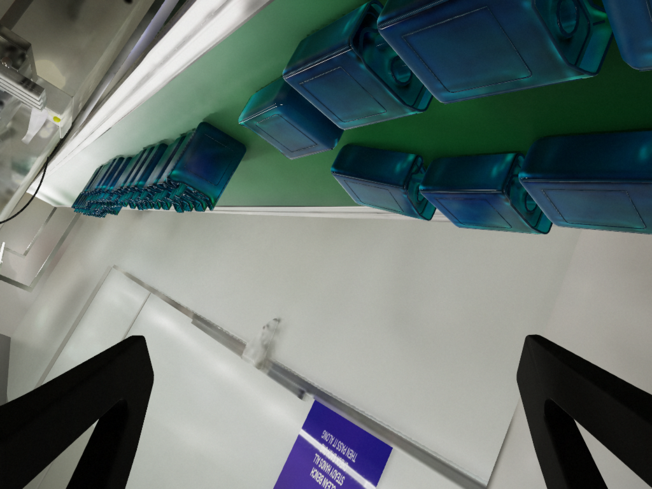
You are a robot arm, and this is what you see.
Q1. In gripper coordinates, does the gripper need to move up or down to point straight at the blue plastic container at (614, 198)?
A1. Down.

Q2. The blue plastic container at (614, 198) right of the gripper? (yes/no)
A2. Yes.

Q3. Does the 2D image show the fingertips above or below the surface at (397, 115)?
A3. Below.

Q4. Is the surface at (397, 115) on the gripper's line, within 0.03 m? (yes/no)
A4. No.

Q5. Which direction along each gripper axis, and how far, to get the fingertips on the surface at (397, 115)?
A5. 0.058 m to the right; 0.025 m down; 0.339 m forward.

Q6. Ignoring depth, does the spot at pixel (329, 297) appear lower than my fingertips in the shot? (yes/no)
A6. No.

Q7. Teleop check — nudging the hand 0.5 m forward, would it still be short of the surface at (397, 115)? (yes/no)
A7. No.

